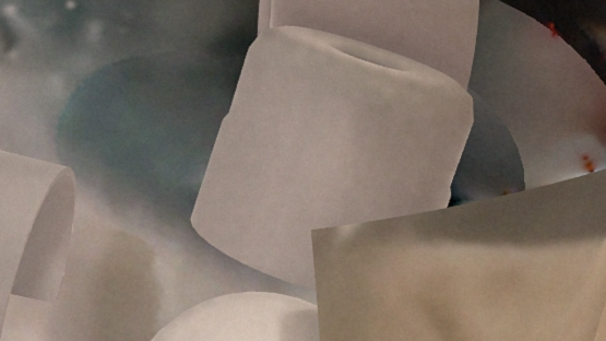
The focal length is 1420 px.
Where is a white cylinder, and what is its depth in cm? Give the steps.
Pixel: (307, 109)
Edge pixels: (220, 127), (448, 203)
Size in pixels = √((448 - 220)² + (203 - 127)²) = 240 px
Actual size ≈ 5.8 cm
Distance from the camera = focal length · actual size / size in pixels = 1420 · 5.8 / 240 = 34.3 cm
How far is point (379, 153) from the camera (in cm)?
32.5
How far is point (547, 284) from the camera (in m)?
0.27
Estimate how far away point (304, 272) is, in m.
0.33
